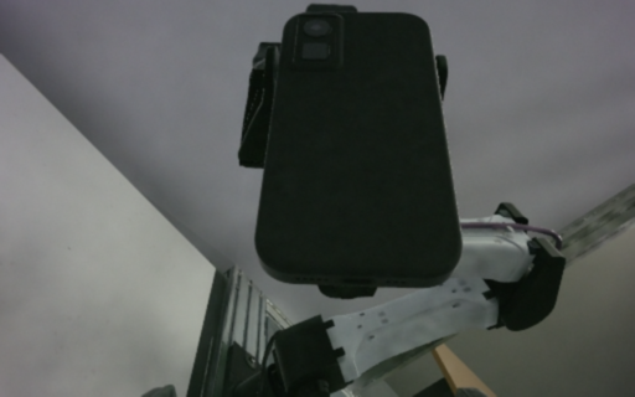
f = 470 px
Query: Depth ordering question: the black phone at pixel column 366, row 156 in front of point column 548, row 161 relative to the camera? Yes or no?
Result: Yes
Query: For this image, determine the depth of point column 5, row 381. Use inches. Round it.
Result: 14 inches
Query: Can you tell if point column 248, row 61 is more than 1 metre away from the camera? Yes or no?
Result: No
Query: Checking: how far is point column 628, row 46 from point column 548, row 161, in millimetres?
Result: 214 millimetres
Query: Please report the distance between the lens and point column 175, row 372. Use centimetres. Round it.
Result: 54 centimetres
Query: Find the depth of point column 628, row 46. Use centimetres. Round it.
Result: 75 centimetres
